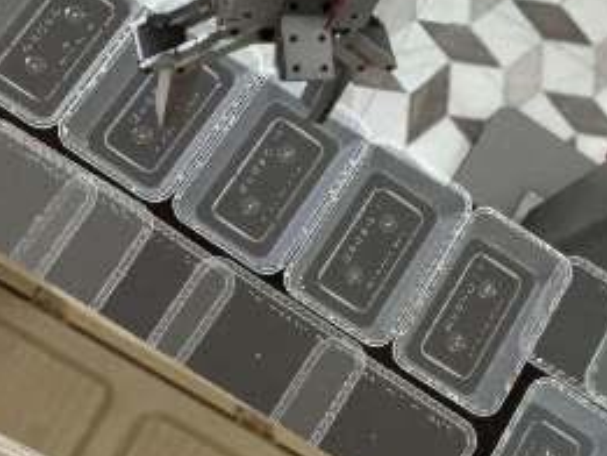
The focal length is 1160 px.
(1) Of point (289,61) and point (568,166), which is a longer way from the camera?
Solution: point (568,166)
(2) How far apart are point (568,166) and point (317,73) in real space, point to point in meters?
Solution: 1.35 metres
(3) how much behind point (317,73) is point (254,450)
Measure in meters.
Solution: 0.14 metres
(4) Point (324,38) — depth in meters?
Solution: 0.62 metres
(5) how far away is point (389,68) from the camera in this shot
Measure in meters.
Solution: 0.70 metres
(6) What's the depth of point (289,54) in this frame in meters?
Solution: 0.62 metres
